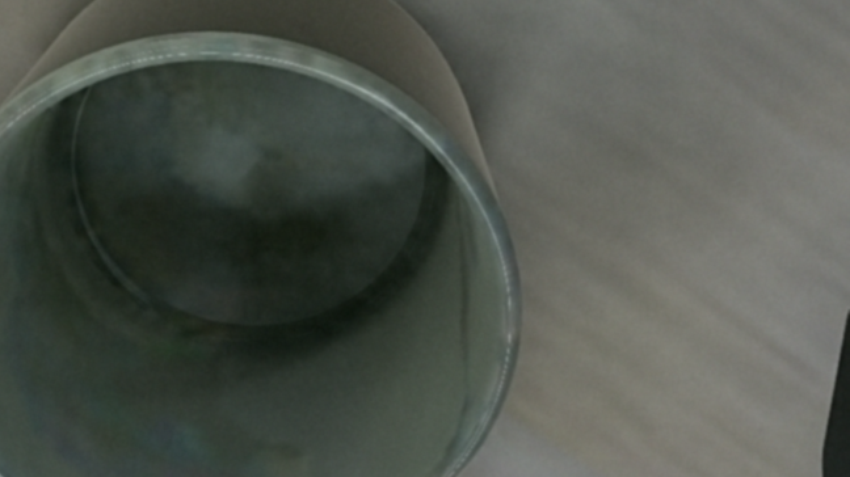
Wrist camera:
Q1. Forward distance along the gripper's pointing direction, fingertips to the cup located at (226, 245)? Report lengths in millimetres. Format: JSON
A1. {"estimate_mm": 43}

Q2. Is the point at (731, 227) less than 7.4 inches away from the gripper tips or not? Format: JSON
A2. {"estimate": true}

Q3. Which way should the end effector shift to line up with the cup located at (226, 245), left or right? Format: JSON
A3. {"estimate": "left"}

